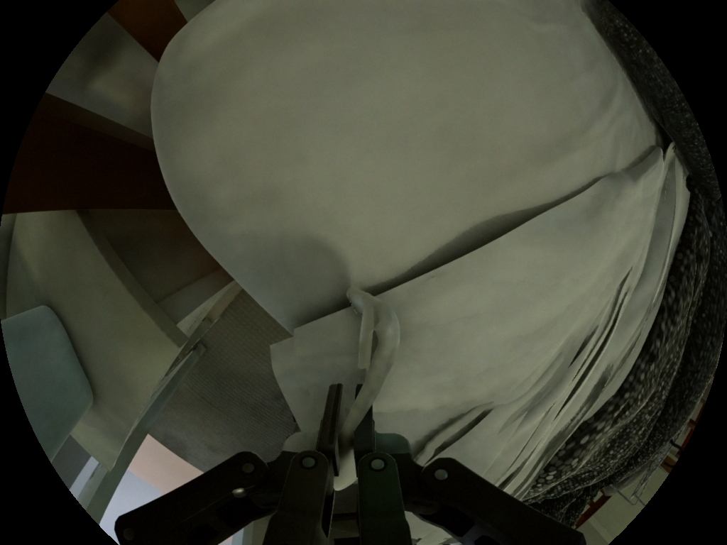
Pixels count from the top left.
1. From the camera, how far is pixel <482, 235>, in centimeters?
12.8 centimeters
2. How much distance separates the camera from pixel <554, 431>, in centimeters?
18.2 centimeters
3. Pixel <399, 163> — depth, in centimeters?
10.7 centimeters
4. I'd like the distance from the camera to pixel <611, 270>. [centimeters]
13.3 centimeters
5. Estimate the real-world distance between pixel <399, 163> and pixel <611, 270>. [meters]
0.191 meters
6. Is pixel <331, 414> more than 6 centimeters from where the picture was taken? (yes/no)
yes
